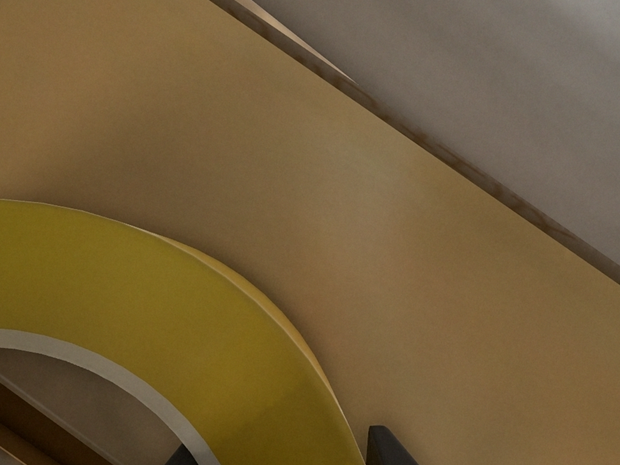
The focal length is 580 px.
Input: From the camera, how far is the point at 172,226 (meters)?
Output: 0.127
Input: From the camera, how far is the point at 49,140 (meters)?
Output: 0.128
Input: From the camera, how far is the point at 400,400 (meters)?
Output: 0.126
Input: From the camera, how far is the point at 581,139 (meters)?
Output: 0.252
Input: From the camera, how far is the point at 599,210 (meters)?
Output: 0.296
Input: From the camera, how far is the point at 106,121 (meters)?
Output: 0.129
